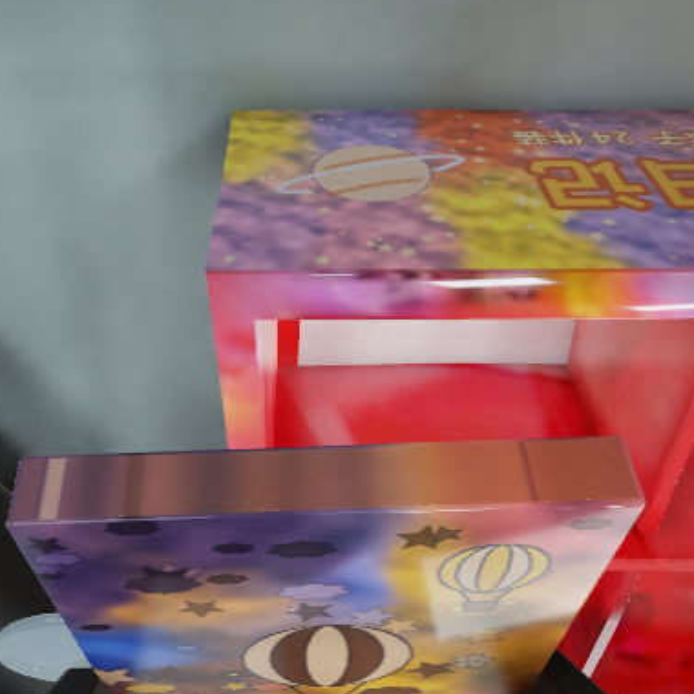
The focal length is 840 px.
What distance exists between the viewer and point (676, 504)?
303 millimetres

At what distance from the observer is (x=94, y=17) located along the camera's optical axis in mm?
246

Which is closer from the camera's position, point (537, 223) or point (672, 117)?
point (537, 223)

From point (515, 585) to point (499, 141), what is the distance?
0.647 ft

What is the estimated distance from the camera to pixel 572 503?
0.234ft

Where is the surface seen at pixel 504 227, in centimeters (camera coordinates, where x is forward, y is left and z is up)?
(21.9, -4.0, 3.1)

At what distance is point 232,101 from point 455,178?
0.264ft

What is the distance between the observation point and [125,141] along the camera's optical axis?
274 mm

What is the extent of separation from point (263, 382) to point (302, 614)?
0.501 ft

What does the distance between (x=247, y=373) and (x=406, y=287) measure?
5.0 centimetres

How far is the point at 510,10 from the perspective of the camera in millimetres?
256

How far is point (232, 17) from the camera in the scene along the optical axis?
249mm

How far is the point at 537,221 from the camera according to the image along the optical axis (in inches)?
8.75

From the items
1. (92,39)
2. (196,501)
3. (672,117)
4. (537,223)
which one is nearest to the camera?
(196,501)

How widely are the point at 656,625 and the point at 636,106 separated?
0.23 meters

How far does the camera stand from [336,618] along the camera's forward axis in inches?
3.46

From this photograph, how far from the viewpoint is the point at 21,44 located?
0.818ft

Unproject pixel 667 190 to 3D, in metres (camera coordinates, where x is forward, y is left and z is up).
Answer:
(0.238, -0.088, 0.044)

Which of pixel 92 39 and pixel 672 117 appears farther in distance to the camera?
pixel 672 117

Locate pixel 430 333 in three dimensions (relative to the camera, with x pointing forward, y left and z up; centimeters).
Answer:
(33.6, -3.2, 0.6)

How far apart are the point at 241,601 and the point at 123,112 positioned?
220 mm

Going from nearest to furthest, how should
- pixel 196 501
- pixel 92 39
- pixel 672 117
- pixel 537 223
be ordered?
pixel 196 501
pixel 537 223
pixel 92 39
pixel 672 117
